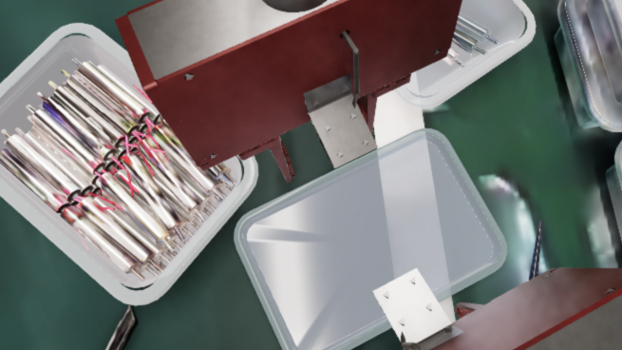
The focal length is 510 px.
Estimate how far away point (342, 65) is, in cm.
25.9
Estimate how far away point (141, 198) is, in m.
0.346
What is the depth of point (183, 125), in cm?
23.9
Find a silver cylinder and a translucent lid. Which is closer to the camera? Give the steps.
Silver cylinder: at (27, 151), depth ≈ 34.0 cm
Translucent lid: at (387, 211), depth ≈ 38.1 cm
Compare the depths: 34.0 < 38.1
Closer to the camera: silver cylinder
